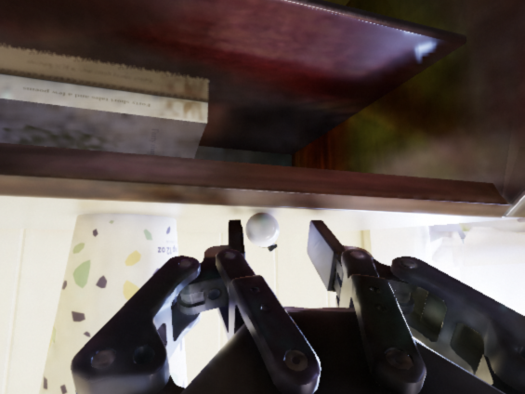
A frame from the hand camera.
In 3D, how far are the fingertips from pixel <520, 151>? 145 mm
Along the line the hand is pointing, how far ahead of the fingertips does pixel <318, 76> lie? 101 mm
Could you tell me the side and height adjustment to line the gripper up with pixel <476, 106>? right 133 mm / up 70 mm
Is the gripper going to be short of pixel <476, 106> even after moving 80 mm in the direction it points? no
